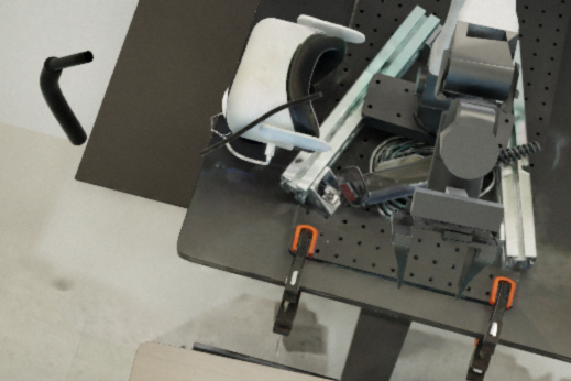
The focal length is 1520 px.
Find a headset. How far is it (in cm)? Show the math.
Position in the image: (255, 87)
Opposite edges: (225, 121), (322, 20)
Apparent size = √((322 - 225)² + (121 - 20)²) = 140 px
Physical size ≈ 19.1 cm
Distance = focal length · physical size / apparent size = 1520 · 19.1 / 140 = 207.4 cm
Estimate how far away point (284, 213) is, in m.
2.009
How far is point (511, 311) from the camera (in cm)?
198.1
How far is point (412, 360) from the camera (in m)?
2.714
